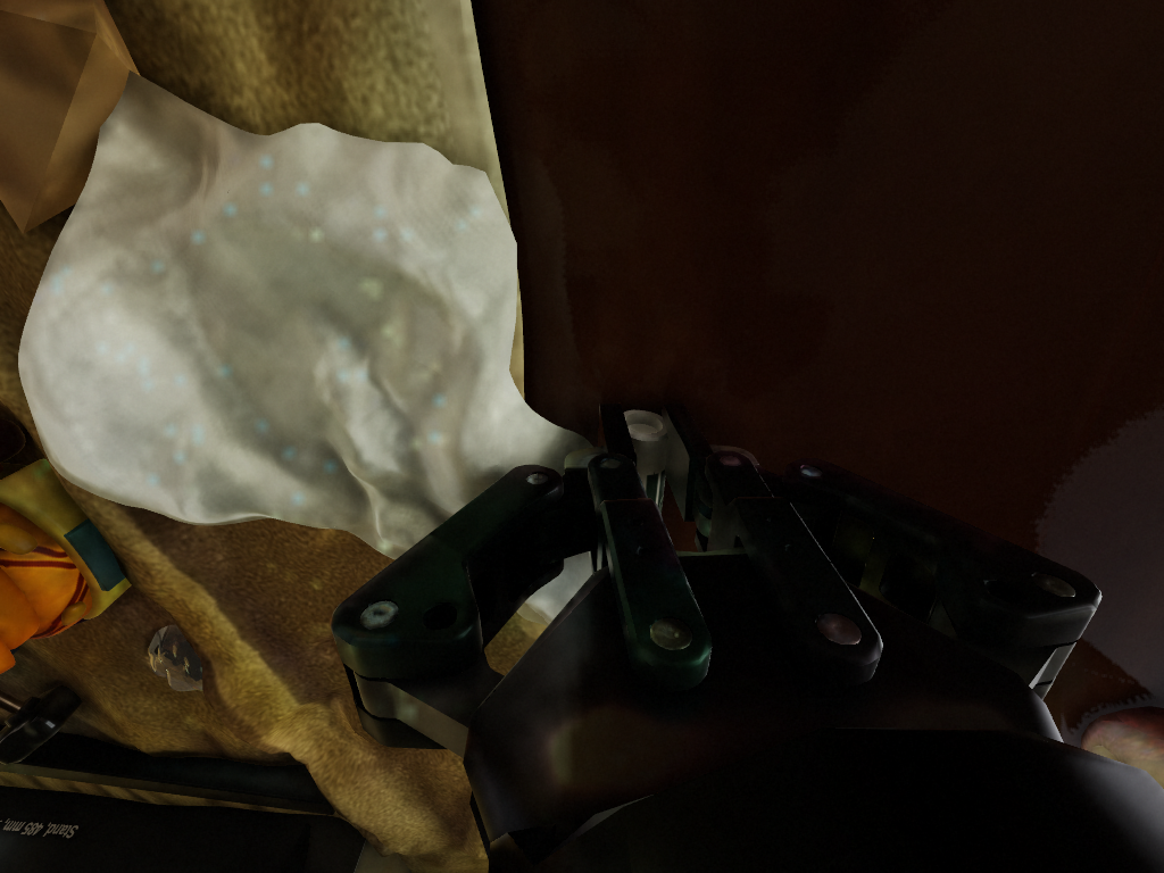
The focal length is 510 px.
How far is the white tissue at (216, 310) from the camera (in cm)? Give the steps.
Real size ≈ 12.0 cm
Endpoints: (45, 268), (515, 386)
Size in the image = √((515 - 45)² + (386 - 268)²) = 485 px
Depth = focal length × real size / size in the image = 510 × 12.0 / 485 = 12.6 cm
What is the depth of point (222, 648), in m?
0.240
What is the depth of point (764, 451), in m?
0.176
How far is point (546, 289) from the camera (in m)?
0.156
